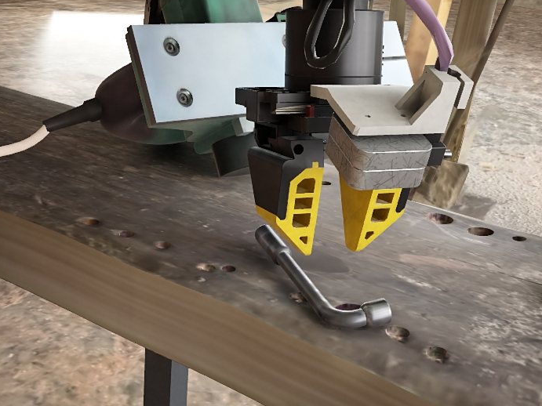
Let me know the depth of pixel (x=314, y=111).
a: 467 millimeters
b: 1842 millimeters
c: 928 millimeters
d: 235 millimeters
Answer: a
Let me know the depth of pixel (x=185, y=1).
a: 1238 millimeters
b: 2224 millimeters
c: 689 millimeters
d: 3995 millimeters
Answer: c
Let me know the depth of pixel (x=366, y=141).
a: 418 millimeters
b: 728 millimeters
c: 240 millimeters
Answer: a
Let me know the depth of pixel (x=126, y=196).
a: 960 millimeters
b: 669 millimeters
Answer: b
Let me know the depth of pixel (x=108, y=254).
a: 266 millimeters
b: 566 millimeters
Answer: b
